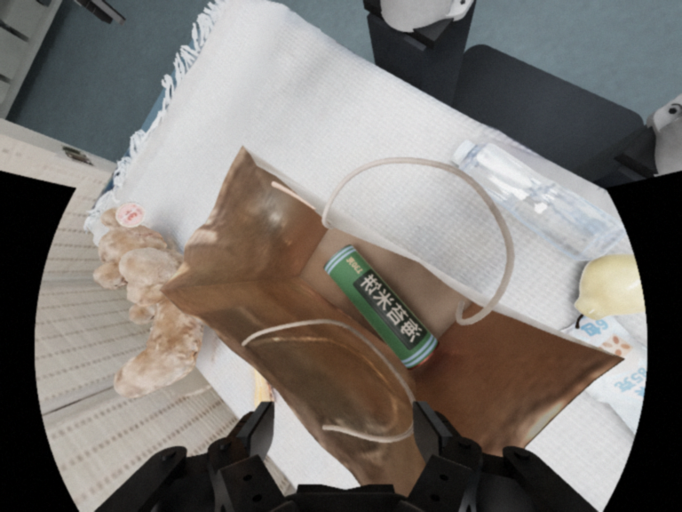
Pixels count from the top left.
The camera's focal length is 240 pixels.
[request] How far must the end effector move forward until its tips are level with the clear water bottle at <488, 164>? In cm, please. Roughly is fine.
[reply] 17 centimetres
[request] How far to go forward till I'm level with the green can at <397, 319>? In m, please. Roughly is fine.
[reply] 0.22 metres
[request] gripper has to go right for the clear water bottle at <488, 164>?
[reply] yes
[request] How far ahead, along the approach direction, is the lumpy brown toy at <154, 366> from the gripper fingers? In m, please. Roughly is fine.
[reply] 0.25 metres
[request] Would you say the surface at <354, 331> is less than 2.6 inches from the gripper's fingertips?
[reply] yes
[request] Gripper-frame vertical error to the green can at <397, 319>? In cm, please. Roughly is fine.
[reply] up by 3 centimetres
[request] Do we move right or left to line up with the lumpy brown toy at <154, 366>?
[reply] left
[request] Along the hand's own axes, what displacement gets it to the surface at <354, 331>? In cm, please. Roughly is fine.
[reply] right by 1 centimetre / up by 5 centimetres / forward by 2 centimetres
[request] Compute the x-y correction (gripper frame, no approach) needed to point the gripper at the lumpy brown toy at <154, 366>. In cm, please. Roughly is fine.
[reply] left by 30 centimetres / down by 5 centimetres
